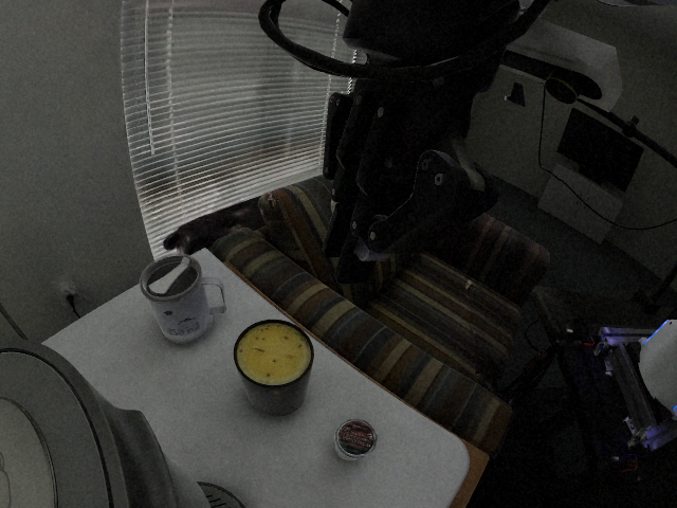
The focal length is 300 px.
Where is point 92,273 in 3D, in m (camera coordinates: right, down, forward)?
(-0.751, 0.060, 0.692)

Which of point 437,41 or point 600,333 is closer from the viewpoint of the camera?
point 437,41

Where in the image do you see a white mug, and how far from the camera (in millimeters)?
[195,309], 372 millimeters

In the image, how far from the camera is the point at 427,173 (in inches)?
3.94

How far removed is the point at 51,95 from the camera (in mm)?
383

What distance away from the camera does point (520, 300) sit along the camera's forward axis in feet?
3.088

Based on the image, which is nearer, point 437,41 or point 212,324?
point 437,41

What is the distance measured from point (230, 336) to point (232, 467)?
200 mm

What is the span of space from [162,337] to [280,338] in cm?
22.1

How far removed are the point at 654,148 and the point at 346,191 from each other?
901 millimetres

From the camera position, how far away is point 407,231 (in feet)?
0.371

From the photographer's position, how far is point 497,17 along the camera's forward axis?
0.077 metres

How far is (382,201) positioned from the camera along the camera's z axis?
0.460 feet

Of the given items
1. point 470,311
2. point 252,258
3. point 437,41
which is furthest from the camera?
point 470,311

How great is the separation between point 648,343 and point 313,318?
0.656 meters

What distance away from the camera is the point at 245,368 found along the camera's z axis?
0.949 ft

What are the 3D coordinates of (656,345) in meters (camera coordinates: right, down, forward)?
(0.551, 0.159, 0.285)

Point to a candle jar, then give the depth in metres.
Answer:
(285, 349), 0.317 metres

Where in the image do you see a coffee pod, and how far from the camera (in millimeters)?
(358, 443), 285 millimeters

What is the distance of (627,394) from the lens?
302 millimetres
